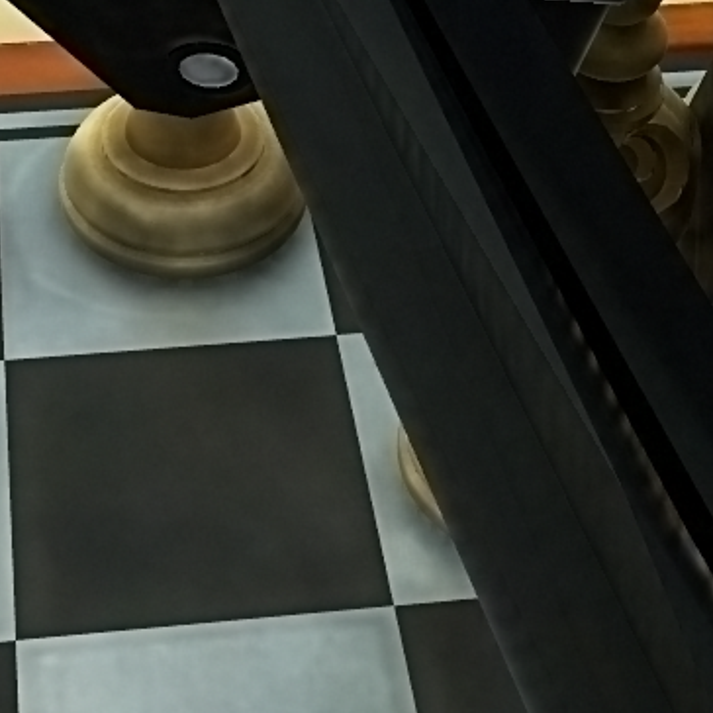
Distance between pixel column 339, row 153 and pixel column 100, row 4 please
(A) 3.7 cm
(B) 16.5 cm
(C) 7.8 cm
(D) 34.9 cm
C
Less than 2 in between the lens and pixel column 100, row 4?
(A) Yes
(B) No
B
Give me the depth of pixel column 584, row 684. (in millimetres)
25 mm.
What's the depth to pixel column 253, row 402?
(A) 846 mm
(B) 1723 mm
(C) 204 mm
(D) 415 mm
C
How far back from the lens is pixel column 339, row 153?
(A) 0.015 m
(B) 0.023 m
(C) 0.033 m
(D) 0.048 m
C
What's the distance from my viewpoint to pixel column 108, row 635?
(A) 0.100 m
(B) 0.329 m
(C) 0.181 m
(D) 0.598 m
C
